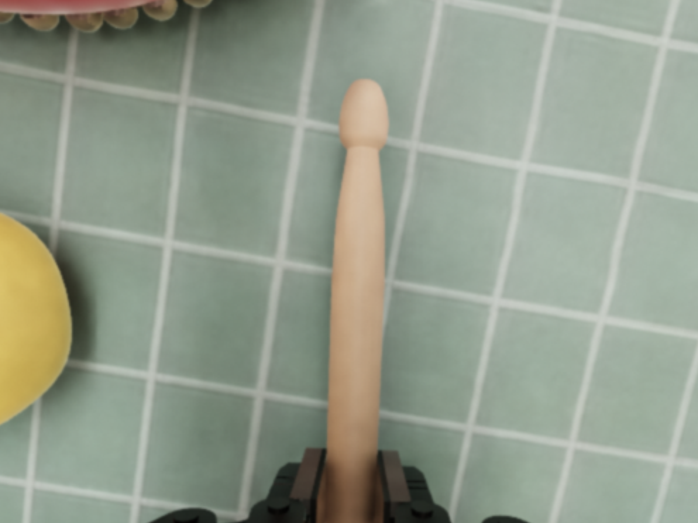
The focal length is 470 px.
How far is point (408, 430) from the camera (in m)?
0.178
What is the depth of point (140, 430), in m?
0.176
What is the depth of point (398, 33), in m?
0.160
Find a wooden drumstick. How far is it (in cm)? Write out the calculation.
Pixel: (357, 279)
Edges: (330, 346), (382, 348)
Apparent size = √((382 − 330)² + (348 − 346)²) = 52 px
Actual size ≈ 1.5 cm
Distance = focal length × actual size / apparent size = 470 × 1.5 / 52 = 13.6 cm
